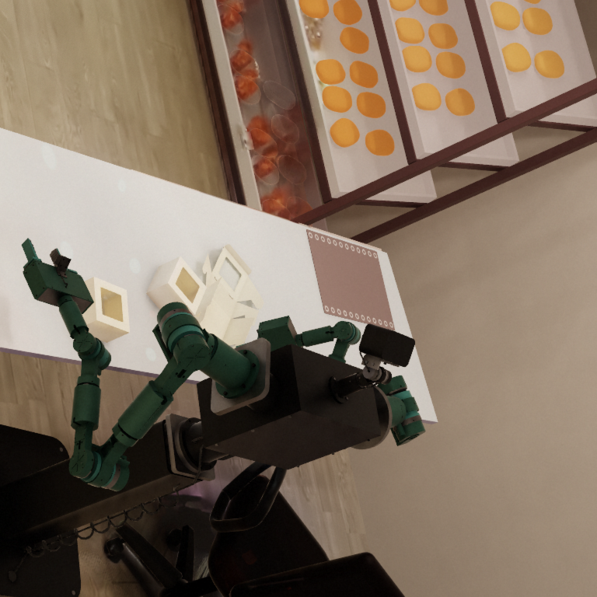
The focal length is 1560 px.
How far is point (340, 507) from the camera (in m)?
6.189
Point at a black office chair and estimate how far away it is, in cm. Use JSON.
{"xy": [288, 553], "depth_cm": 497.2}
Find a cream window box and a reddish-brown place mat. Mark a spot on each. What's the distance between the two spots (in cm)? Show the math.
Cream window box: pixel (180, 275), depth: about 425.1 cm
Reddish-brown place mat: pixel (347, 298), depth: about 511.2 cm
Gap in the image plane: about 48.6 cm
Depth gap = 511.2 - 425.1 = 86.1 cm
Distance = sqrt(gap in the image plane^2 + depth gap^2) = sqrt(48.6^2 + 86.1^2) = 98.9 cm
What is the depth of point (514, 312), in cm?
603.1
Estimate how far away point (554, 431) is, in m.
5.859
